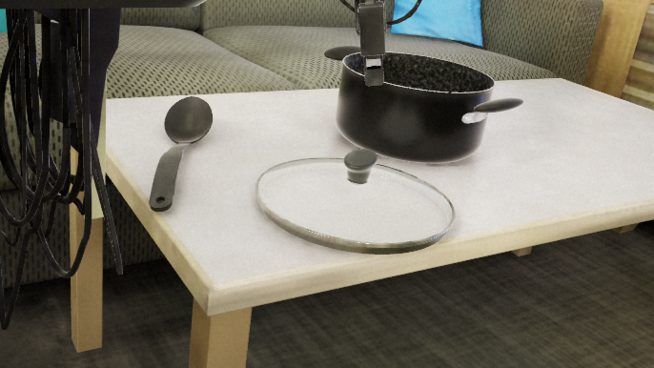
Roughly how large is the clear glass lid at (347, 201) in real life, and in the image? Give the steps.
Physical span ~ 23.0 cm
Endpoints: (258, 201), (450, 201)
Span in the image = 450 - 258 = 192 px
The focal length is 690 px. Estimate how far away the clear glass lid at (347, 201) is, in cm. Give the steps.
Depth = focal length * physical span / span in the image = 690 * 23.0 / 192 = 82.7 cm
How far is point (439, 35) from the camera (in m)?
1.959
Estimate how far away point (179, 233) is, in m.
0.710
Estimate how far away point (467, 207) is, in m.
0.852
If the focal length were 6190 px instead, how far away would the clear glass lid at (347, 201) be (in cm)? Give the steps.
Depth = focal length * physical span / span in the image = 6190 * 23.0 / 192 = 741.5 cm
